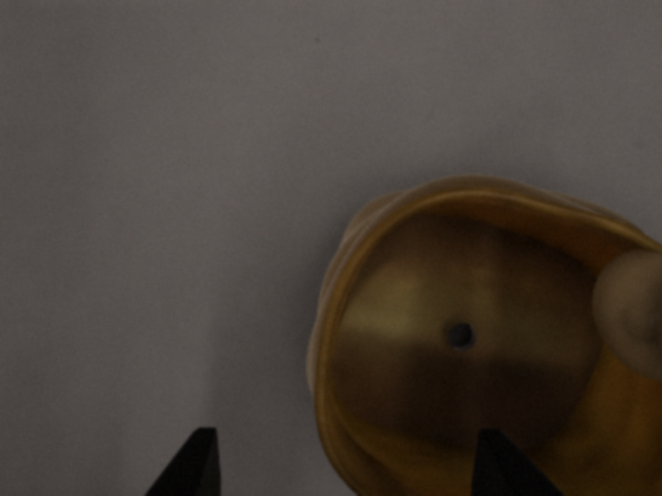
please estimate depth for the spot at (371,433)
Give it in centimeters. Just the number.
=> 20.5
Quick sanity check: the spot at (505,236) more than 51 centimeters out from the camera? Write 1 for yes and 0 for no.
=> 0
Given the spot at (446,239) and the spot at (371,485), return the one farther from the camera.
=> spot at (446,239)
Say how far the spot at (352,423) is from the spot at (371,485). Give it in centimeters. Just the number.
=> 5.9
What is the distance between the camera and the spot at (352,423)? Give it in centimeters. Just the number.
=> 20.4
